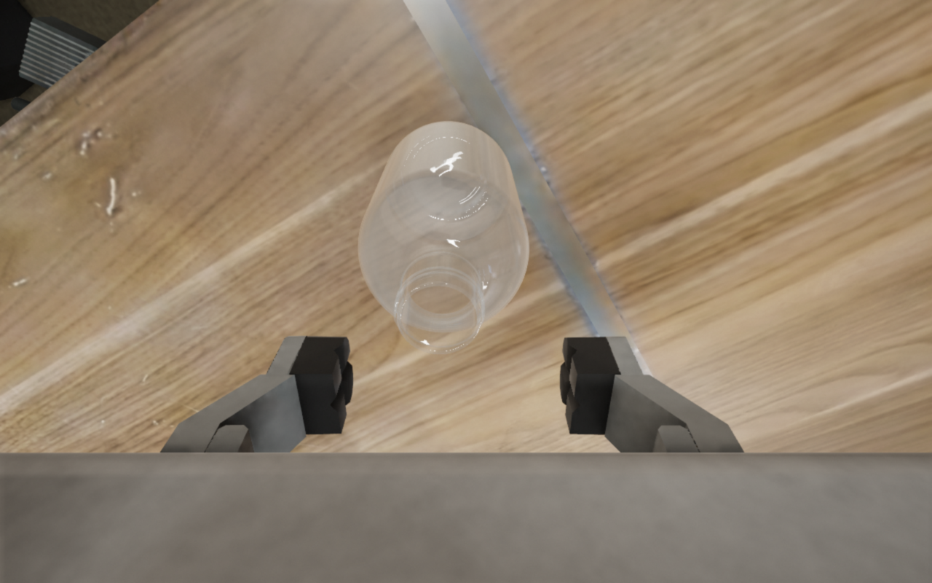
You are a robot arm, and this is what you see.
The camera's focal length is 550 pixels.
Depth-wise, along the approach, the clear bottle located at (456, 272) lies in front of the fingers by 27 millimeters.
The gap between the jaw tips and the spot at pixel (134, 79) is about 225 millimeters.
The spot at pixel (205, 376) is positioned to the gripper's left.
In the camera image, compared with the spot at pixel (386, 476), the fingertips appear higher.
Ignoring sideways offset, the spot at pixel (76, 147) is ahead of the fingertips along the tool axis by 159 millimeters.
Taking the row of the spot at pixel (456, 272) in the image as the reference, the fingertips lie below it.
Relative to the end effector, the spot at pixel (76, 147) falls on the left.
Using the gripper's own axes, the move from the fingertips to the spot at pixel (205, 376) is 159 millimeters to the left, 131 millimeters down and 157 millimeters forward.
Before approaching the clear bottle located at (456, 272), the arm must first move 0 millimeters to the left and 10 millimeters up.
